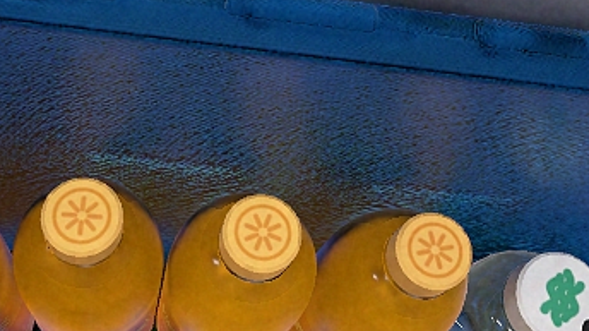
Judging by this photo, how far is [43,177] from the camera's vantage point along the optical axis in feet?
1.357

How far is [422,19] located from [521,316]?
16.0 cm

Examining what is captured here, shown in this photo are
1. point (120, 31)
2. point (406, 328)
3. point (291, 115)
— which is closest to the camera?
point (120, 31)

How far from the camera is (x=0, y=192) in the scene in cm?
44.0

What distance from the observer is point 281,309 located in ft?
1.244

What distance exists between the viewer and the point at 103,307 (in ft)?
1.234

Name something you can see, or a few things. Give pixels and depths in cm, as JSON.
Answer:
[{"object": "yellow capped juice bottle", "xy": [76, 244], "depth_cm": 33.9}]

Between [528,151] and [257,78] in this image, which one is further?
[528,151]

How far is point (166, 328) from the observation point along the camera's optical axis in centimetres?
47.6

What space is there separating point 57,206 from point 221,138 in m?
0.066

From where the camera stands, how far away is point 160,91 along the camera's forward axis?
0.316 metres

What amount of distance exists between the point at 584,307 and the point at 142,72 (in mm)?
221

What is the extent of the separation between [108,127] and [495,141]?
14.4 centimetres

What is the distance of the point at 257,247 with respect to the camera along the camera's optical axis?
347 mm

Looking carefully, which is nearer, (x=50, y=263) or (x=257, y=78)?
(x=257, y=78)

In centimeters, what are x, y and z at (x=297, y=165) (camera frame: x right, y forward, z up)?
(0.1, 37.9, 0.0)

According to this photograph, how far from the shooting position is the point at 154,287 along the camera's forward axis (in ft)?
1.326

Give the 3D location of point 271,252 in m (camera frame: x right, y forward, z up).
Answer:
(-0.009, 0.347, -0.032)
